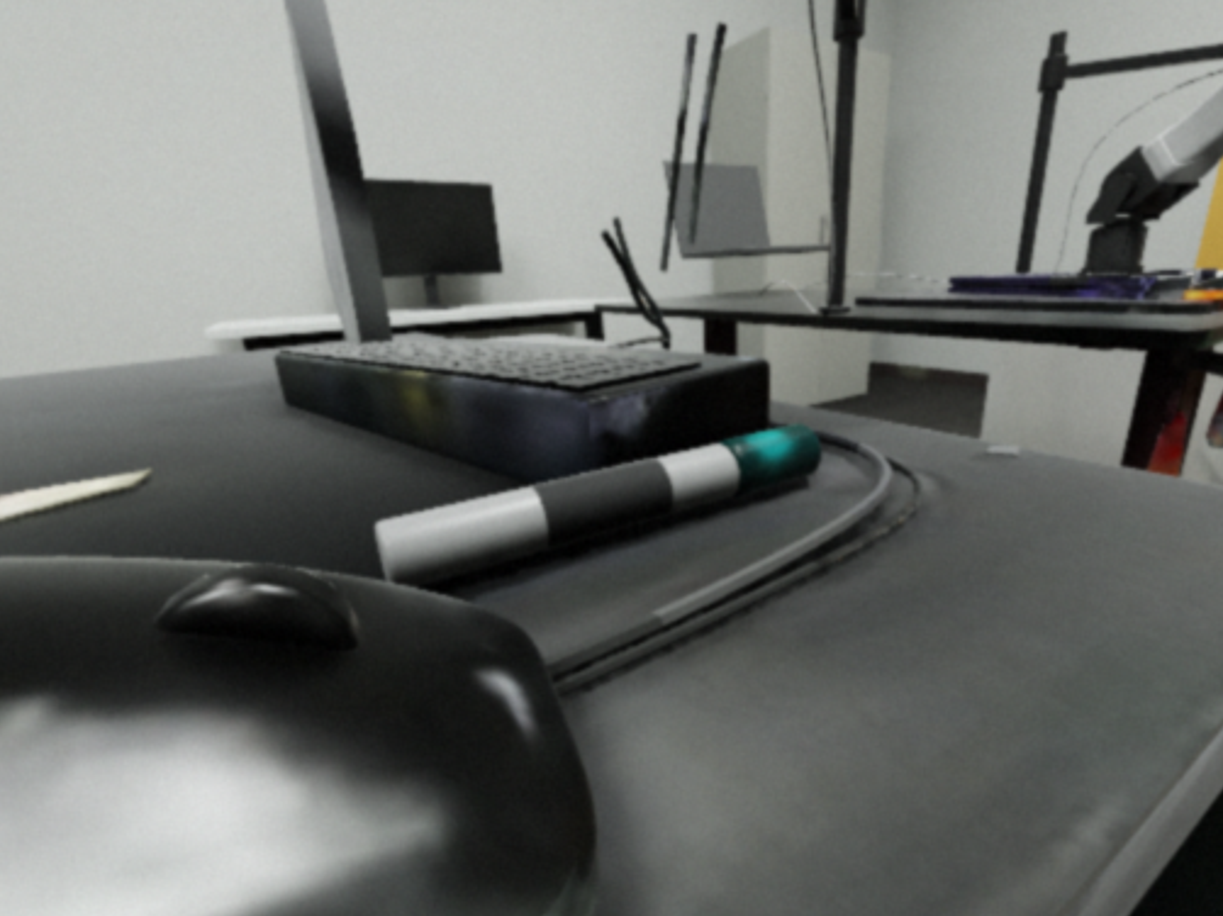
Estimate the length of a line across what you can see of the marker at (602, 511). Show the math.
Real size ≈ 1.6 cm
Edges: (593, 472), (608, 533)
Apparent size = √((608 − 593)² + (533 − 472)²) = 63 px
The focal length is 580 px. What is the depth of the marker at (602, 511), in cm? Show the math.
Distance = focal length × real size / apparent size = 580 × 1.6 / 63 = 14.7 cm
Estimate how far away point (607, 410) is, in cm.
15.9
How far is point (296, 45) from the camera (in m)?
0.33
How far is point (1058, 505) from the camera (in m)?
0.16
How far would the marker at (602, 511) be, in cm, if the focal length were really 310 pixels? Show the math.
Distance = focal length × real size / apparent size = 310 × 1.6 / 63 = 7.9 cm
